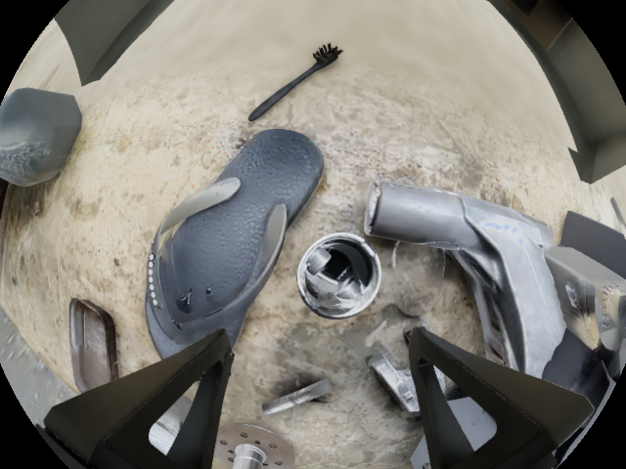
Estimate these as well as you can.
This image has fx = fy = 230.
- Does the steel shaft at 281,404 or the black brush at 270,103 sit farther from the camera?
- the black brush
- Does the grey flip flop at 207,269 or the spot at pixel 163,399 sit farther from the camera?
- the grey flip flop at 207,269
- Does the spot at pixel 415,206 or the brown metal tray at 91,338 sit farther from the camera?
- the brown metal tray at 91,338
- Does the spot at pixel 100,355 or the spot at pixel 198,369 sit farther from the camera?
- the spot at pixel 100,355
